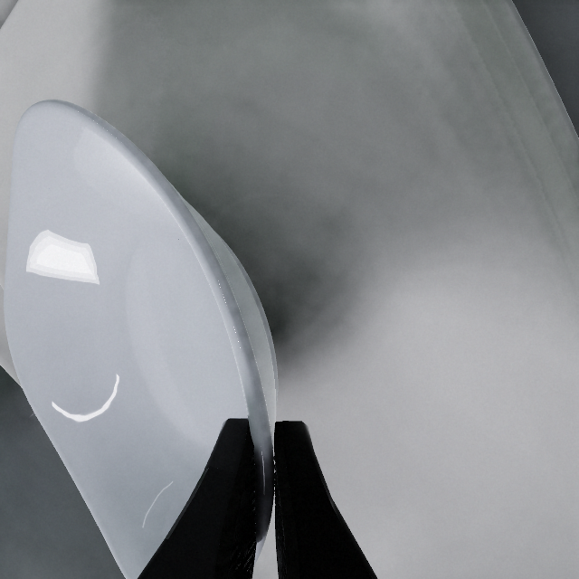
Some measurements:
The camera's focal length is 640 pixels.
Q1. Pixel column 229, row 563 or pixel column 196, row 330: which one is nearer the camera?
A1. Pixel column 229, row 563, by the look of it.

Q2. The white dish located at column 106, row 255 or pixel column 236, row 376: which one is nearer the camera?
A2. Pixel column 236, row 376, by the look of it.

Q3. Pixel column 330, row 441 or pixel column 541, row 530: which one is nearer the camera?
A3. Pixel column 541, row 530, by the look of it.

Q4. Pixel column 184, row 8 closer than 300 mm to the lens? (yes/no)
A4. yes

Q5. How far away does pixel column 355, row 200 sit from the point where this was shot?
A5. Roughly 158 mm from the viewpoint.

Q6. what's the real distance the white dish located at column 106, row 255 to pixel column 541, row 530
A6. It comes to 143 mm.

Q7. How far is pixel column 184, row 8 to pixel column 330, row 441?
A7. Looks like 130 mm.

